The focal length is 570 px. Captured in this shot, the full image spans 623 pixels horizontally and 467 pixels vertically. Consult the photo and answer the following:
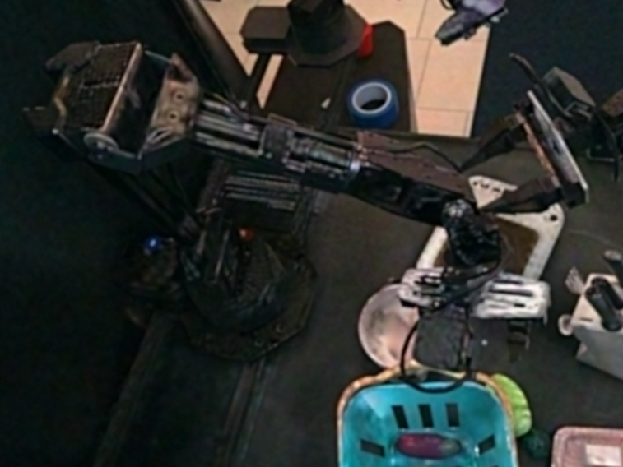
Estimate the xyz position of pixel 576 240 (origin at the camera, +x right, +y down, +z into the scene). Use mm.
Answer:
(370, 10, 781)

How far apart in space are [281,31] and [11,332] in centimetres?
68.1

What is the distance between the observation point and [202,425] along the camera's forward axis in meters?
0.793

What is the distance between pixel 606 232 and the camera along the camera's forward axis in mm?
776

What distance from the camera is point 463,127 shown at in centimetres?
182.2

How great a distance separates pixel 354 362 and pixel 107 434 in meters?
0.354

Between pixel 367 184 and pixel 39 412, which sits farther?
pixel 39 412

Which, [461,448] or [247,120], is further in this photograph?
[461,448]

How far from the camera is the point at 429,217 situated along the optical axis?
0.503 m

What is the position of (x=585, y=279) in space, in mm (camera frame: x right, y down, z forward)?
(369, 61, 754)

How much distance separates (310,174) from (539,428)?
44.0cm

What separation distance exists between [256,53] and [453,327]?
0.745m

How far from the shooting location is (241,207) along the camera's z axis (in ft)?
3.106

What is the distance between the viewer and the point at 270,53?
106.0 cm

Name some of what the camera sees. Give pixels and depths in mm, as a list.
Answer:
- knife (616,258): 570 mm
- tape roll (361,122): 1186 mm

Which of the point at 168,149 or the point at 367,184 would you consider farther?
the point at 367,184

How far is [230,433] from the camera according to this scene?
763mm

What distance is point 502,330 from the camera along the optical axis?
0.750 m
